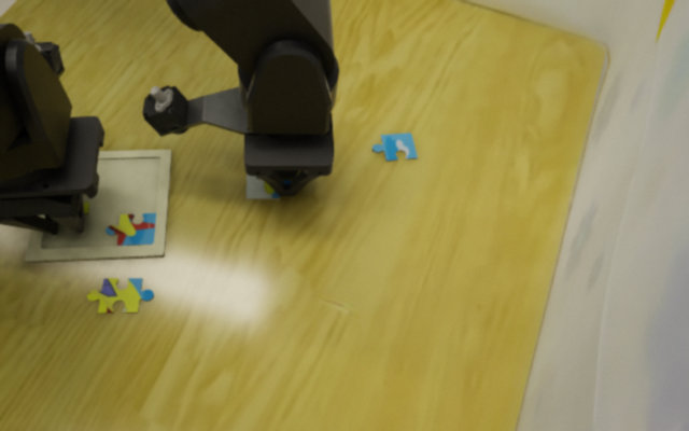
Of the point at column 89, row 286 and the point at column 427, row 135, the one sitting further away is the point at column 427, row 135.
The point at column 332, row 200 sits 57.8 cm from the camera.
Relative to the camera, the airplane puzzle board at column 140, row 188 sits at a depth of 57.0 cm.
